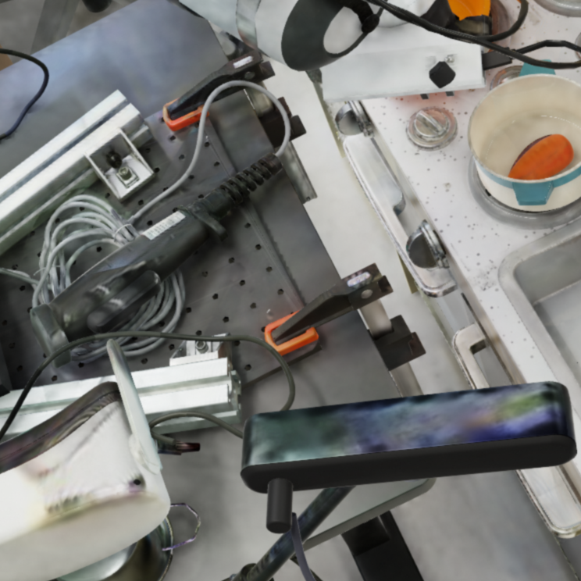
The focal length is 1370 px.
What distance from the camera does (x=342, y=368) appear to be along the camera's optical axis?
1092 mm

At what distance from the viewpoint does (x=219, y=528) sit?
1052 mm

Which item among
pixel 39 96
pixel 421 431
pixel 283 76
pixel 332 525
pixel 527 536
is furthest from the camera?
pixel 283 76

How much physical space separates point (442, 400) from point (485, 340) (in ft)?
2.324

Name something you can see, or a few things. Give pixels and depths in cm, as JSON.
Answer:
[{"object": "cream container", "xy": [533, 116], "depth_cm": 134.7}, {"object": "orange toy carrot", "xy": [543, 161], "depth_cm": 129.7}, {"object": "stove knob", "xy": [429, 128], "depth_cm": 138.6}, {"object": "white curved shell", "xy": [71, 493], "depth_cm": 91.6}]

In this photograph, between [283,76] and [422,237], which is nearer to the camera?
[422,237]

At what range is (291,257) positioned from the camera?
45.53 inches

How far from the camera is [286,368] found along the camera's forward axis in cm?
103.4

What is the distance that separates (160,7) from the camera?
134.1 centimetres

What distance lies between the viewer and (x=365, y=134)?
1487 mm

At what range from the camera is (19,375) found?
115.4cm

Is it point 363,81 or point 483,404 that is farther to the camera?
point 363,81

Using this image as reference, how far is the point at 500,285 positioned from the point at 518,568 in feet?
1.889

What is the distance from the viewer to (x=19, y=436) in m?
0.946

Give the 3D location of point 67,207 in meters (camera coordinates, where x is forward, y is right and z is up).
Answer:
(1.198, -0.196, 0.073)

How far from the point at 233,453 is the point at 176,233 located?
190 mm

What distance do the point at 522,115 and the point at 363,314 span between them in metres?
0.346

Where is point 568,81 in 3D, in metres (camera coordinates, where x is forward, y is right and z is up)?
(1.289, 0.260, 0.196)
